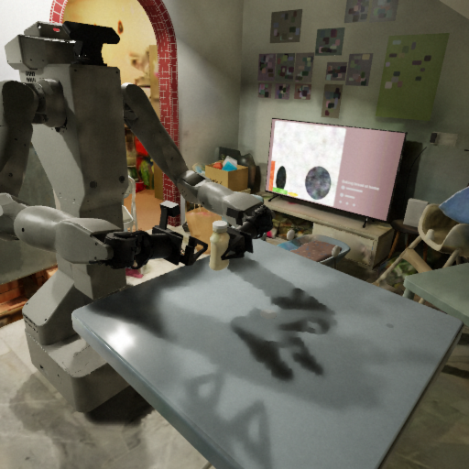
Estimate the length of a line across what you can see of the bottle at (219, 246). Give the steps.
True size ≈ 11.2 cm
Edge pixels: (218, 271), (220, 232)
Size in the image = √((220 − 218)² + (271 − 232)²) = 39 px
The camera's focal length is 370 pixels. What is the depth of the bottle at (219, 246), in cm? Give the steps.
Distance from the camera = focal length × true size / size in the image = 370 × 11.2 / 39 = 106.3 cm
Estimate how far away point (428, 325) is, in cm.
102.5
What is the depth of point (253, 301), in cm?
108.7
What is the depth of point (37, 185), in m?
2.151
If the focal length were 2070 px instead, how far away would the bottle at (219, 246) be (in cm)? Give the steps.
Distance from the camera = focal length × true size / size in the image = 2070 × 11.2 / 39 = 594.5 cm
